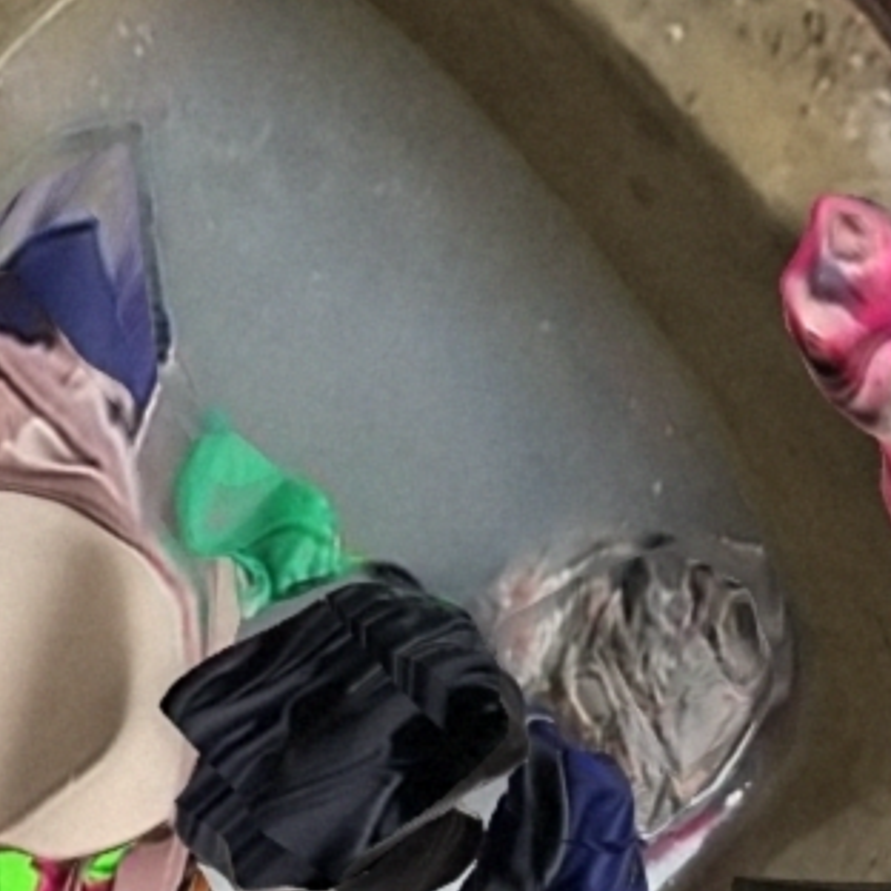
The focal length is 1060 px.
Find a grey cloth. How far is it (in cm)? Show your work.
Location: (678, 721)
Opposite edges: (568, 740), (750, 591)
Size in the image = sqrt((750 - 568)^2 + (740 - 591)^2) = 235 px
True size: about 8.5 cm
Depth = focal length * true size / size in the image = 1060 * 8.5 / 235 = 38.3 cm
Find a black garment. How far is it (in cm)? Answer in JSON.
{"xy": [378, 686], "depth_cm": 33.4}
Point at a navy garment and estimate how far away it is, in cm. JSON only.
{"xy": [92, 244], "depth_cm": 31.1}
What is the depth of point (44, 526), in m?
0.350
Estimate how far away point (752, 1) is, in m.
0.247
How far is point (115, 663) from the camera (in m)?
0.337
